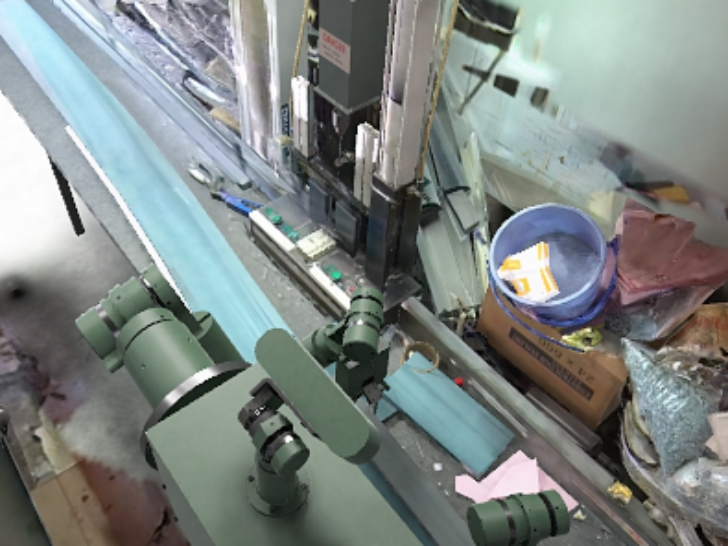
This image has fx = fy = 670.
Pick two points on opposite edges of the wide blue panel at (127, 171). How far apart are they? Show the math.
True size ≈ 18.4 cm
Opposite edges: (107, 186), (158, 149)
Size in pixels = √((158 − 107)² + (186 − 149)²) = 63 px
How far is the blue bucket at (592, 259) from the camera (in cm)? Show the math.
True size ≈ 24.9 cm
Opposite edges: (523, 328), (577, 208)
Size in pixels = √((577 − 523)² + (328 − 208)²) = 132 px
Depth = focal length × true size / size in pixels = 670 × 24.9 / 132 = 126.4 cm
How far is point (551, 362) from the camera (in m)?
1.351
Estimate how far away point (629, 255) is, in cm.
123.3
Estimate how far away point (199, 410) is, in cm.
81.5
